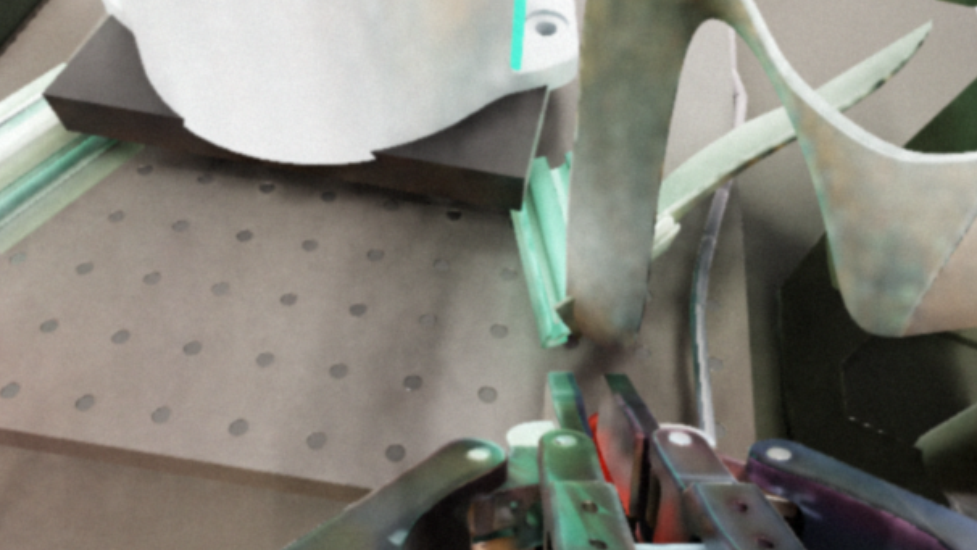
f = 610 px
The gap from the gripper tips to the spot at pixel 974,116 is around 130 mm.
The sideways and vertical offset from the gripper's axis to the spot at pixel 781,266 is 97 mm right and 19 mm up.
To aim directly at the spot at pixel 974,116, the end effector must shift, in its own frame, up.
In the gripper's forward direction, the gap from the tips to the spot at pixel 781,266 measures 93 mm.
